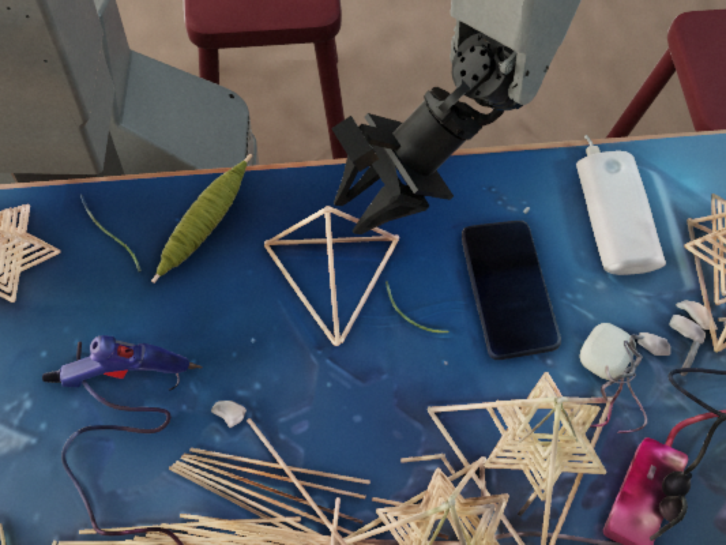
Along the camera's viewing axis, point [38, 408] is 1.045 m out.
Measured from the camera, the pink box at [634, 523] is 0.975 m away.
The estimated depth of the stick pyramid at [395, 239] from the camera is 1.134 m.
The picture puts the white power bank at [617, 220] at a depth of 1.130 m.
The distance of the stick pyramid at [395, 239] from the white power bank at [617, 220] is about 0.258 m.
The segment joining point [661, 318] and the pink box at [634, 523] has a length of 0.249 m.
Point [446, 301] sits 1.112 m from the camera.
